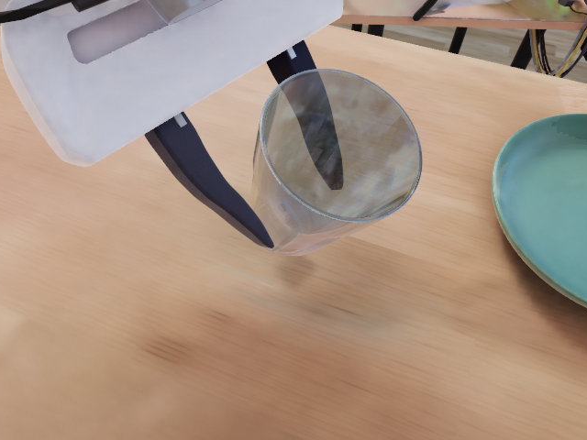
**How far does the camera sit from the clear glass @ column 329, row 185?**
30.1 centimeters

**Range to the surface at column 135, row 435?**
27.1 centimeters

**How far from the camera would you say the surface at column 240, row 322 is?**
30.8 centimeters

